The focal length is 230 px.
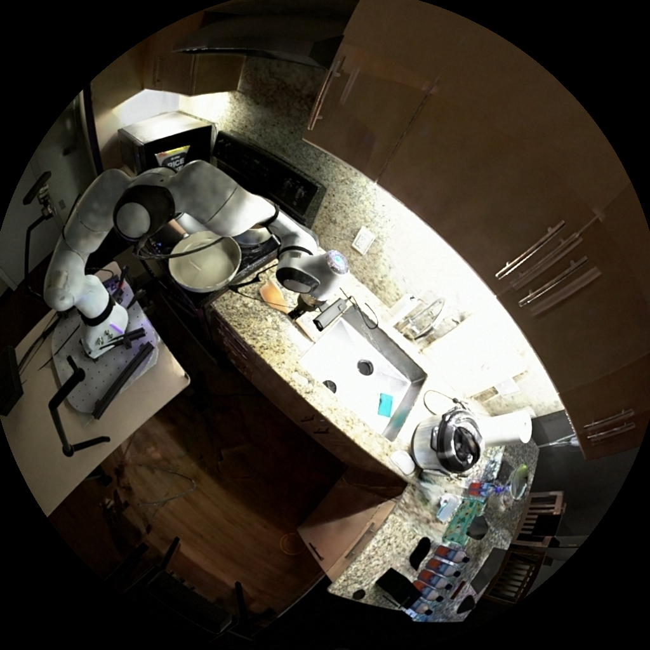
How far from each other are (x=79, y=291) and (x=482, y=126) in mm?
949

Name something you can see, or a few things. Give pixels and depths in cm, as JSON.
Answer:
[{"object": "pressure cooker", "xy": [454, 449], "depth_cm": 62.5}, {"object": "cabinet door", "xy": [337, 513], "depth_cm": 98.7}, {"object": "wall cupboard door", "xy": [572, 400], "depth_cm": 40.1}]

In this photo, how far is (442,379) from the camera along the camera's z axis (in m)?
1.042

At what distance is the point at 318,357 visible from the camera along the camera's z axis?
1.050 metres

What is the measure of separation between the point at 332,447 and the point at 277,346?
0.779 metres

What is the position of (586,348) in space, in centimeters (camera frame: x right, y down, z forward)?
(66.6, 6.1, 31.9)

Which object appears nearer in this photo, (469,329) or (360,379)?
(469,329)

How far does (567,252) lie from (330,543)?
1.401 metres

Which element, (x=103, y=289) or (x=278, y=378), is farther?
(x=278, y=378)

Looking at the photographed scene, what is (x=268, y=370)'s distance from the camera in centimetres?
96.6

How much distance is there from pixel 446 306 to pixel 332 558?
1180mm

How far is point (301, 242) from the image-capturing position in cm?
56.8

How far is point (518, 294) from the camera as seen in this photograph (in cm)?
41.3

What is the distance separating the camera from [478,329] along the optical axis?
0.822 m

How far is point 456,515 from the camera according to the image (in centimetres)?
72.7

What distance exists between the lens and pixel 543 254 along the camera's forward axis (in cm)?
32.1

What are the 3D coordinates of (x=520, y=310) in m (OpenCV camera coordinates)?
(0.477, -0.036, 0.429)

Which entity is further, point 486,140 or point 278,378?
point 278,378
